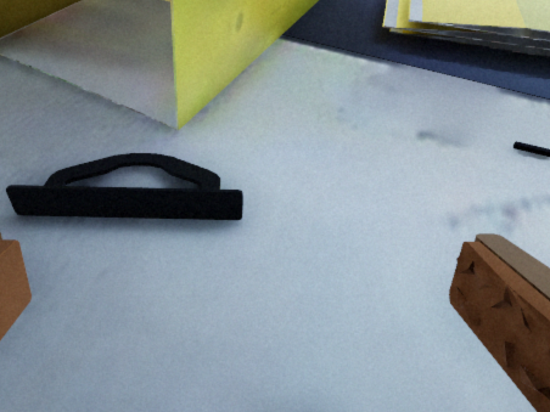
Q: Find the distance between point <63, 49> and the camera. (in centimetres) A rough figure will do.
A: ~16 centimetres.
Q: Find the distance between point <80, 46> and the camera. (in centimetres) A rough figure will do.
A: ~16 centimetres.
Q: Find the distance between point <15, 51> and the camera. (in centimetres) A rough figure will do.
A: ~15 centimetres.
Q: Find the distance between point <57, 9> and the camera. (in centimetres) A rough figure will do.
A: ~18 centimetres.
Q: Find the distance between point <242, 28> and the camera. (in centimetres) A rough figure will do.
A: ~14 centimetres.
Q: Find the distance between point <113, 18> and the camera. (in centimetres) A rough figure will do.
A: ~18 centimetres.
